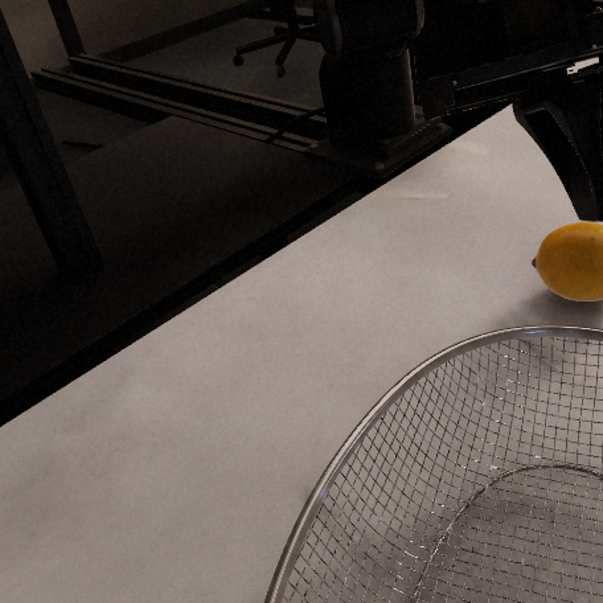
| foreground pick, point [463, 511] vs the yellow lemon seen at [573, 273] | Point [463, 511]. |
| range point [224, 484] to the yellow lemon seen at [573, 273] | 26.7 cm. |
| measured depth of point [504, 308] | 50.4 cm. |
